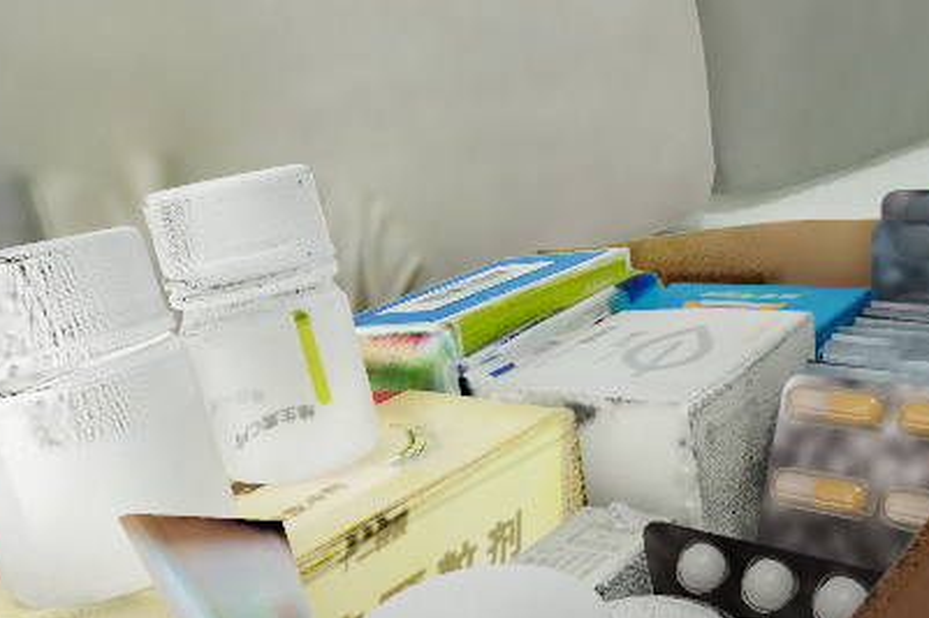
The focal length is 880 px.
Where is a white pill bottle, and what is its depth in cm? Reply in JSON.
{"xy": [49, 468], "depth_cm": 13.8}
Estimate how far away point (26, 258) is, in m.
0.133
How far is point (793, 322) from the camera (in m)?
0.230
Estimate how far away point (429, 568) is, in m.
0.176
